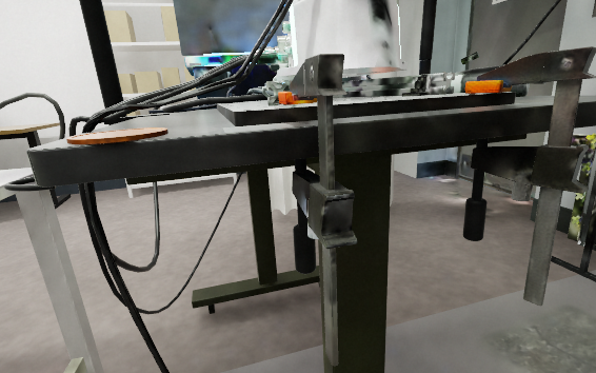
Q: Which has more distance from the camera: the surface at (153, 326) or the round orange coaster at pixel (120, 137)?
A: The surface at (153, 326).
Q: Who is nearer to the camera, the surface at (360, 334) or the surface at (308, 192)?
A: The surface at (308, 192).
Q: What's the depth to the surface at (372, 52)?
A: Approx. 0.385 m.
